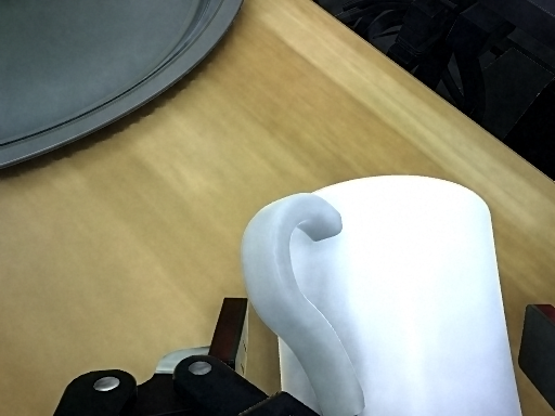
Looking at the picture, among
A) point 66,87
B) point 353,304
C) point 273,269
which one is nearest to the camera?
point 273,269

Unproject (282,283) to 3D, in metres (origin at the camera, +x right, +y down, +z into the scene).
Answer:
(0.001, 0.016, 0.110)

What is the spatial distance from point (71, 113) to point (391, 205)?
6.16 inches

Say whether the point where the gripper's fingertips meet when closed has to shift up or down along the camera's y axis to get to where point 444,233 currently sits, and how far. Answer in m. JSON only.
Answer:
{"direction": "up", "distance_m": 0.026}

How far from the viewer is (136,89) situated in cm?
23.1

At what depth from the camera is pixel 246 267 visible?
114 mm

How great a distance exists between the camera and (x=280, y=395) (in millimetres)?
95

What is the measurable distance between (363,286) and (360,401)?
1.10 inches

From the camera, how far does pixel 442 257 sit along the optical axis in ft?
0.444

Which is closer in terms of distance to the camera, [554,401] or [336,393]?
[336,393]

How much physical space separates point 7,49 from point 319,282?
0.649ft

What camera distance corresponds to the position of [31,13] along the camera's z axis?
260mm

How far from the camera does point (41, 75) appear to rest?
0.238 m

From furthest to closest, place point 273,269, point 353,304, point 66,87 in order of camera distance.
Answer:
point 66,87, point 353,304, point 273,269

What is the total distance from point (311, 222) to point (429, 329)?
0.129ft

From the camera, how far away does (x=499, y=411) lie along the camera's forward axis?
0.123 metres

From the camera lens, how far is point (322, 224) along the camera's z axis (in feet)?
0.451

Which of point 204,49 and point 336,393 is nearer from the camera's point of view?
point 336,393

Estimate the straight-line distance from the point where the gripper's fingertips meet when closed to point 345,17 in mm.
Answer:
332

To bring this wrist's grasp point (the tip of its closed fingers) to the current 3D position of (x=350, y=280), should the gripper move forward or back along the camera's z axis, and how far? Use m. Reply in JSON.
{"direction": "back", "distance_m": 0.035}

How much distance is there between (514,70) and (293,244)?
1409 millimetres

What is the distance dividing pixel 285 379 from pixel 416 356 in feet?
0.128

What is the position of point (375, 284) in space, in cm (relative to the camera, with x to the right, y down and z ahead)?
(2.5, 1.9, 13.2)

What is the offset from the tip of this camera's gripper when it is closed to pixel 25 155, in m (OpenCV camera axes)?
(-0.132, -0.054, 0.032)

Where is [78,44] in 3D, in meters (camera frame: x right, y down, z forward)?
(-0.097, -0.080, 0.253)

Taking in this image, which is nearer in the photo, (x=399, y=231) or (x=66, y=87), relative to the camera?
(x=399, y=231)

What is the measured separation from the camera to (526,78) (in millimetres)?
1352
